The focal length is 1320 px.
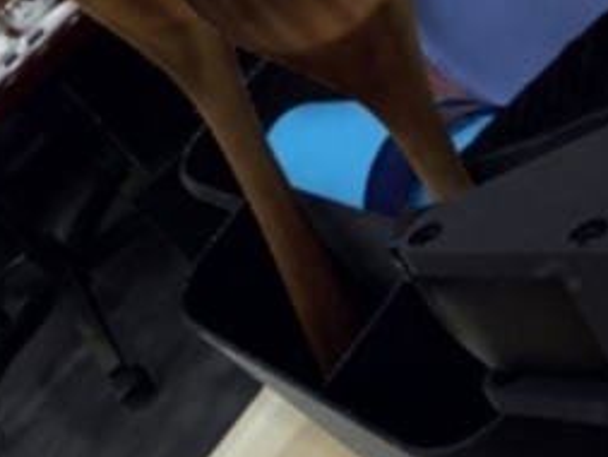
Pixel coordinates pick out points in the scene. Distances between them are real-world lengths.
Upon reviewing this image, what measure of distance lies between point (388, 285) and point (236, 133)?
7.7 centimetres

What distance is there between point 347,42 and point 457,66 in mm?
225

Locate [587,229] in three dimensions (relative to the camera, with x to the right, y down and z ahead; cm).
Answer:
(4.3, 0.0, 19.9)

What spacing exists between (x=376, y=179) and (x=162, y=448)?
1742 mm

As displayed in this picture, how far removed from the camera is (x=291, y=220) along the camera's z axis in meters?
0.388

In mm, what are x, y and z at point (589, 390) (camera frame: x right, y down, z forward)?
(47, 27, 219)

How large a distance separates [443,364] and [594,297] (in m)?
0.172

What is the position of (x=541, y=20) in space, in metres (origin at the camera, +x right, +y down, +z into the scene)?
(0.091, -0.079, 0.499)

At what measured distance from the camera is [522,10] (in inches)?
19.56

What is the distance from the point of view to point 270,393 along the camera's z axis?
0.567m

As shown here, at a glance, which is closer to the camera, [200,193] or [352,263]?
[352,263]

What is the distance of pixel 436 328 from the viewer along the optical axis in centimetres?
36.4

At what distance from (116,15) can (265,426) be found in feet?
0.820

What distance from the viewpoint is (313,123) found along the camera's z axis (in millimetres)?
521

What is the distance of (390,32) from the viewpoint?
0.269 m

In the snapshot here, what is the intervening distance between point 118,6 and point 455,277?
16.1cm

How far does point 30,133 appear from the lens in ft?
6.859

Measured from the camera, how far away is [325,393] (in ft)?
1.145

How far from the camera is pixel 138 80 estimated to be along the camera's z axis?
1.590 m
